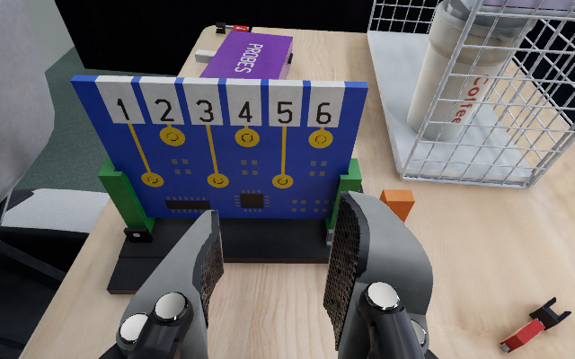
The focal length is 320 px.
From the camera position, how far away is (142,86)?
194 mm

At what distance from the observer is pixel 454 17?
0.310m

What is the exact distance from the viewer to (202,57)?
1.607ft

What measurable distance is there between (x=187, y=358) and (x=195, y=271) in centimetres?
2.3

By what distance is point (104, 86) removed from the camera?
194mm

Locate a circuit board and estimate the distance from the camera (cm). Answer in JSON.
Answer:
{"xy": [164, 161], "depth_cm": 24.1}

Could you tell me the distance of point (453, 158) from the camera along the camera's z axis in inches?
15.21

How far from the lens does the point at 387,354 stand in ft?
0.214

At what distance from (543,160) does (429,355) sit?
1.239 feet

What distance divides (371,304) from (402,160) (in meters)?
0.333

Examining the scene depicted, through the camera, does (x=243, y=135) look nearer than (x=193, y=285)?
No

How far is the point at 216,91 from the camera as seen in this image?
19.7 cm

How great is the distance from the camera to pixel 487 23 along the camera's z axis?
303mm

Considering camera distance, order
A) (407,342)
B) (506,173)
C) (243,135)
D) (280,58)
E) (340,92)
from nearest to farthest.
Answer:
(407,342), (340,92), (243,135), (506,173), (280,58)

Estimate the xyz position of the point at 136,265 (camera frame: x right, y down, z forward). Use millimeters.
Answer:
(-135, 76, 285)

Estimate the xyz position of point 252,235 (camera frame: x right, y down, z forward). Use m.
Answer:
(-0.033, 0.054, 0.309)

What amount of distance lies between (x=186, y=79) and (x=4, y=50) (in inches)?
6.40
